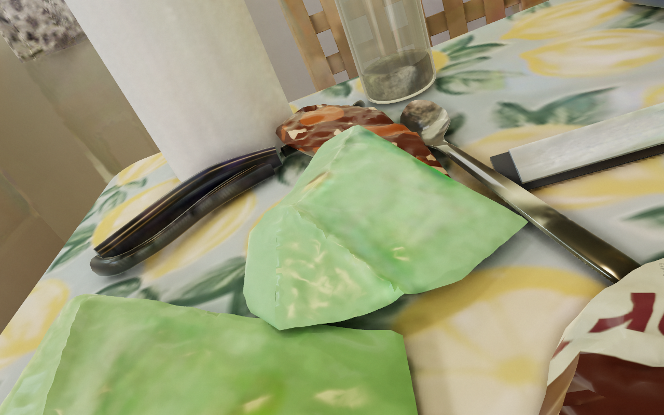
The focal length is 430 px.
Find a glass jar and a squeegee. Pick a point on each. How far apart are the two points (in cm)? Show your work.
Glass jar: pixel (388, 60), depth ≈ 27.7 cm
Squeegee: pixel (626, 143), depth ≈ 16.9 cm
Difference in the image plane ≈ 10.7 cm
Depth difference = 27.7 - 16.9 = 10.8 cm
Total distance = √(difference in the image plane² + depth difference²) = √(10.7² + 10.8²) = 15.2 cm
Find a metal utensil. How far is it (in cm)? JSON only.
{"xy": [424, 123], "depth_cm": 25.0}
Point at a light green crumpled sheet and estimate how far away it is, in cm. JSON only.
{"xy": [350, 231], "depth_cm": 15.6}
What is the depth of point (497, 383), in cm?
11.9
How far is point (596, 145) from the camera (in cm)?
17.2
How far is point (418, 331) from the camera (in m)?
0.141
